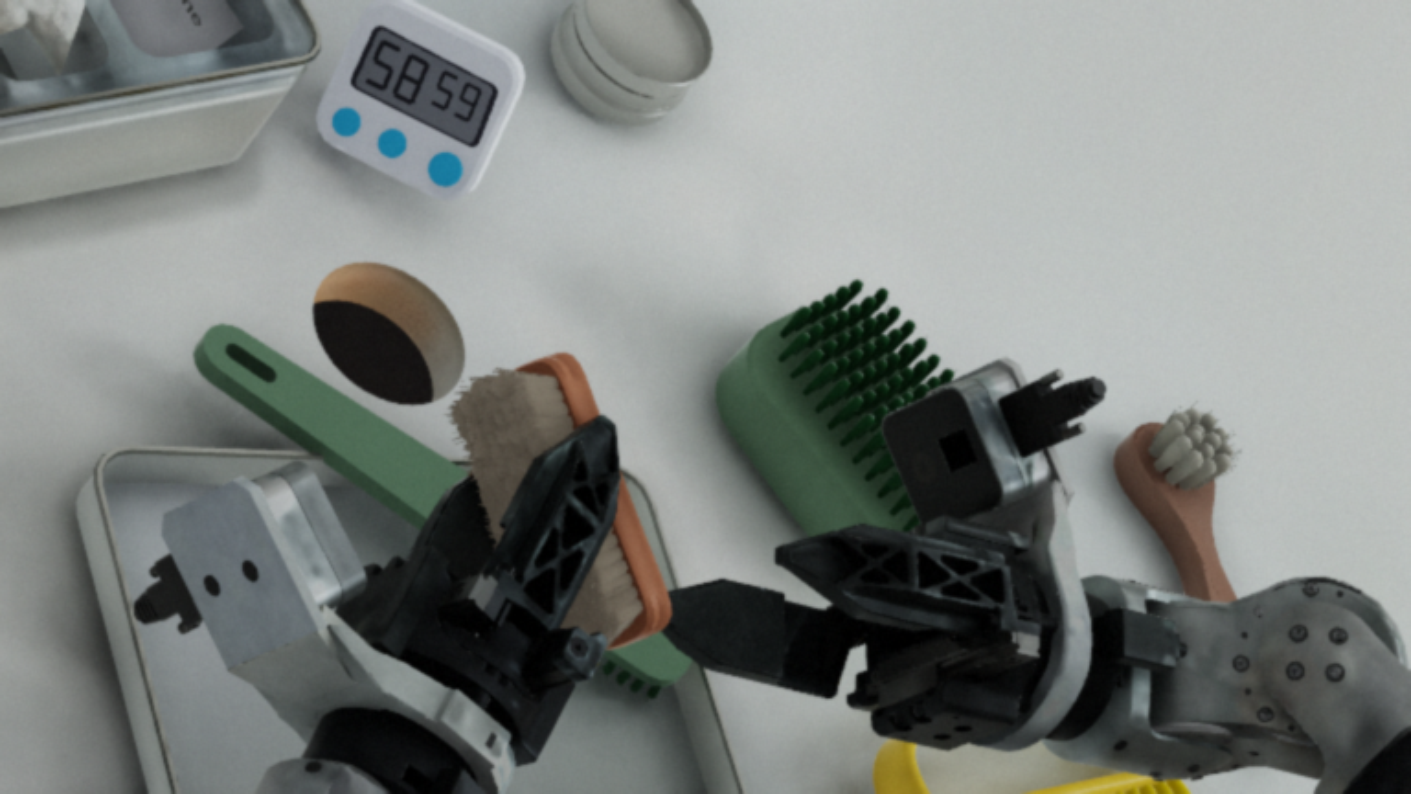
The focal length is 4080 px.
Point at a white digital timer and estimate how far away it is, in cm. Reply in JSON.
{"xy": [451, 78], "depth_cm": 143.6}
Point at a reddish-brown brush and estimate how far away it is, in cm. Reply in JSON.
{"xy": [1162, 475], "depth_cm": 157.2}
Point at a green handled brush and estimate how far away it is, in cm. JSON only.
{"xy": [293, 399], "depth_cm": 135.4}
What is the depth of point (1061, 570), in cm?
128.0
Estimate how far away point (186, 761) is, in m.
1.283
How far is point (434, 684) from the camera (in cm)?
112.7
